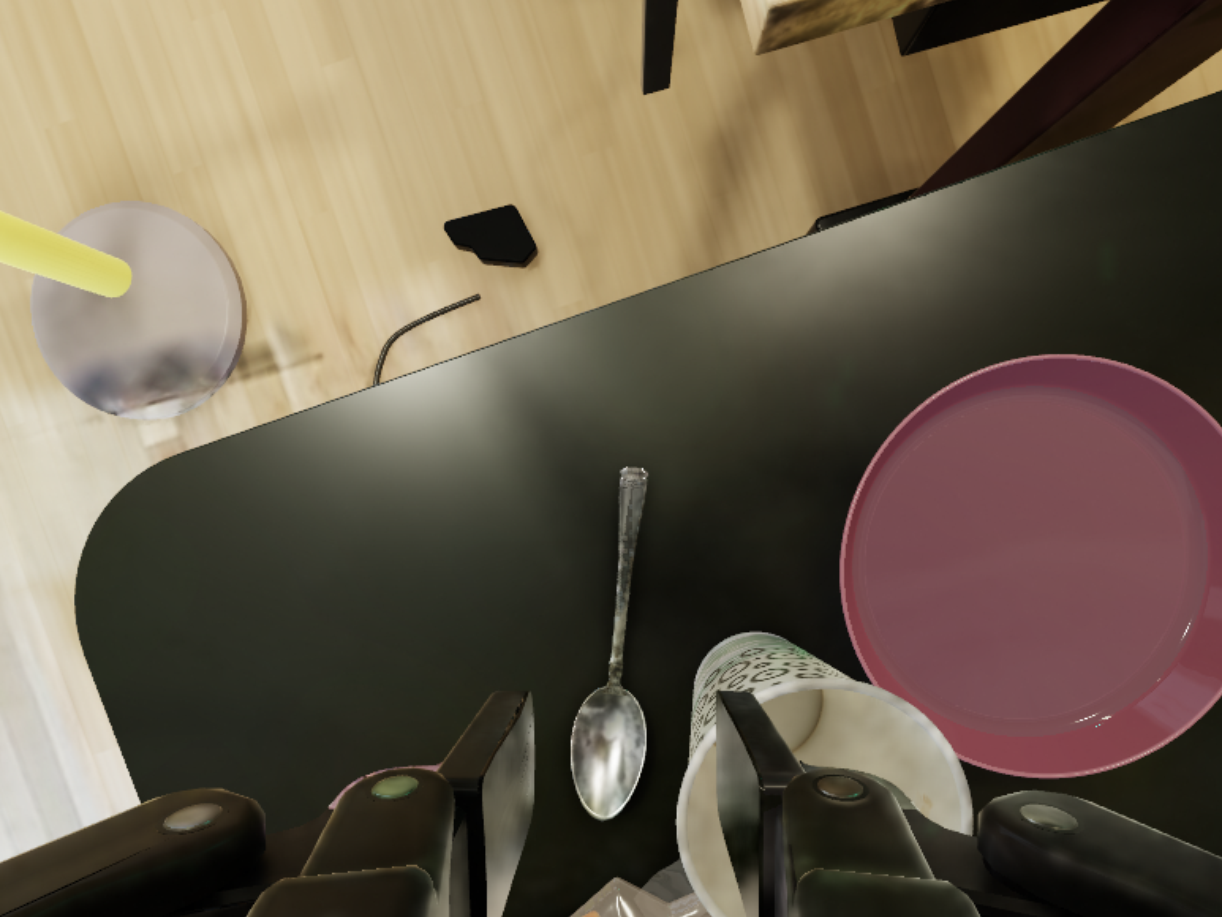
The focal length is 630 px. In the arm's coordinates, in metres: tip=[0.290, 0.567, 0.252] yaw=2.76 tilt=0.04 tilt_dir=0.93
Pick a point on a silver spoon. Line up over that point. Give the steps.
Silver spoon: pixel (607, 789)
Spot straight below the gripper: (628, 576)
Gap right in the picture ~ -0.010 m
Gap up in the picture ~ -0.100 m
Picture right, in the arm's axes = (cos(yaw), sin(yaw)) = (cos(2.76), sin(2.76)) = (-0.928, 0.372)
Picture up, in the arm's axes = (-sin(yaw), cos(yaw)) = (-0.372, -0.928)
Move = gap right * picture right + gap up * picture up = -0.010 * (-0.928, 0.372) + (-0.100) * (-0.372, -0.928) = (0.046, 0.089) m
Goal = tip + move = (0.290, 0.567) + (0.046, 0.089) = (0.336, 0.656) m
Length of the move = sqrt(0.046**2 + 0.089**2) = 0.100 m
Already lined up (within 0.02 m)? 0.100 >= 0.02, so no
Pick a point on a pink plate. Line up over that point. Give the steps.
Pink plate: pixel (1048, 590)
Spot straight below the gripper: (628, 576)
Gap right in the picture ~ 0.196 m
Gap up in the picture ~ -0.006 m
Picture right, in the arm's axes = (cos(yaw), sin(yaw)) = (cos(2.76), sin(2.76)) = (-0.928, 0.372)
Picture up, in the arm's axes = (-sin(yaw), cos(yaw)) = (-0.372, -0.928)
Move = gap right * picture right + gap up * picture up = 0.196 * (-0.928, 0.372) + (-0.006) * (-0.372, -0.928) = (-0.180, 0.078) m
Goal = tip + move = (0.290, 0.567) + (-0.180, 0.078) = (0.110, 0.645) m
Length of the move = sqrt((-0.180)**2 + 0.078**2) = 0.196 m
Already lined up (within 0.02 m)? 0.196 >= 0.02, so no
